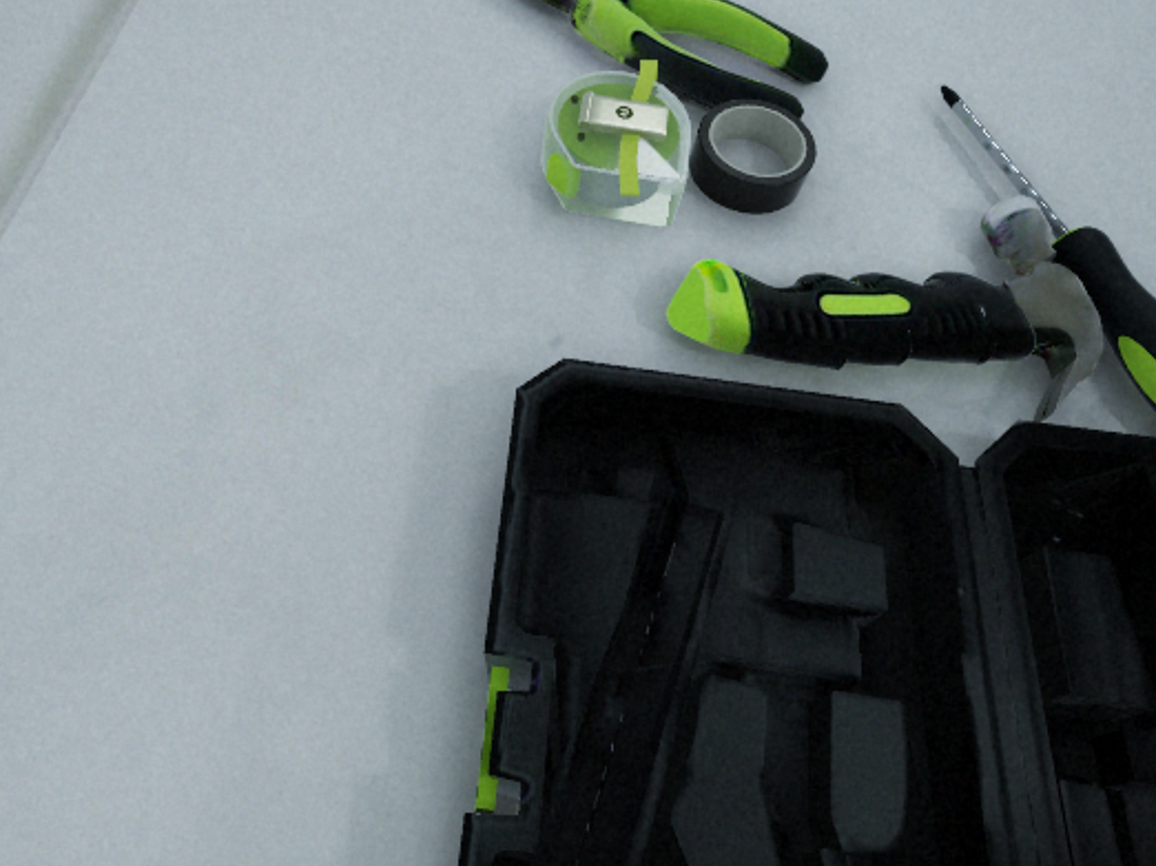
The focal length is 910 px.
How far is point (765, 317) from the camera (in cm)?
34.0
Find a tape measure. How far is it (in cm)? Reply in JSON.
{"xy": [638, 162], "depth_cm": 36.5}
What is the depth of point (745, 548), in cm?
30.6
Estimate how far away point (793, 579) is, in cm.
29.0
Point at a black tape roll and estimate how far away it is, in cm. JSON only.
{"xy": [729, 191], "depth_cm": 38.3}
